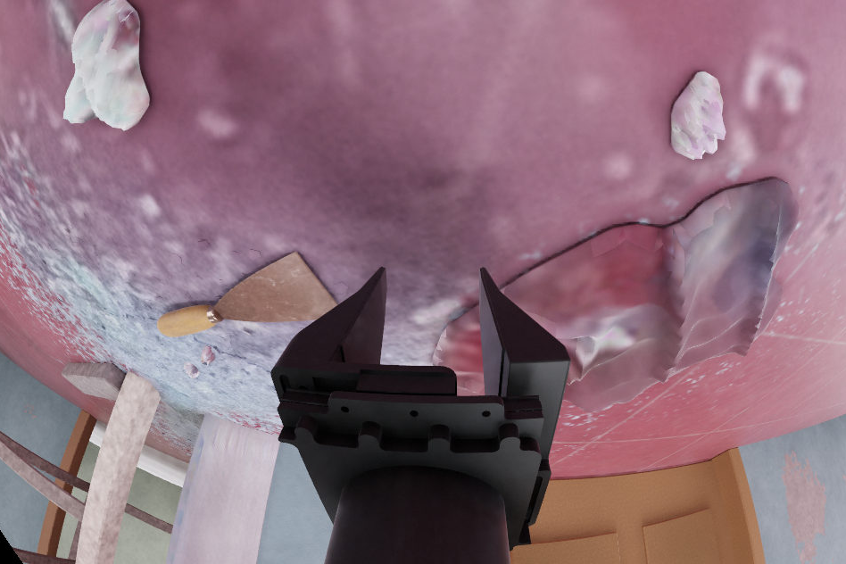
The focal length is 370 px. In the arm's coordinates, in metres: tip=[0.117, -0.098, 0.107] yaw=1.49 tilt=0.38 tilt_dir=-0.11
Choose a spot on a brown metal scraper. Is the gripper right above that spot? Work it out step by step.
Brown metal scraper: at (288, 294)
Going straight down, the gripper lands at: (437, 216)
Error right in the image: about -0.120 m
Error up in the image: about -0.071 m
Image right, in the arm's axes = (cos(yaw), sin(yaw)) = (cos(1.49), sin(1.49)) = (0.081, 0.997)
Image up, in the arm's axes = (-sin(yaw), cos(yaw)) = (-0.997, 0.081)
Move = error right * image right + error up * image up = -0.120 * (0.081, 0.997) + (-0.071) * (-0.997, 0.081) = (0.061, -0.125) m
Target = tip + move = (0.117, -0.098) + (0.061, -0.125) = (0.178, -0.223) m
Length of the move = sqrt(0.061^2 + (-0.125)^2) = 0.139 m
Lined up (within 0.02 m)? 0.139 >= 0.02, so no
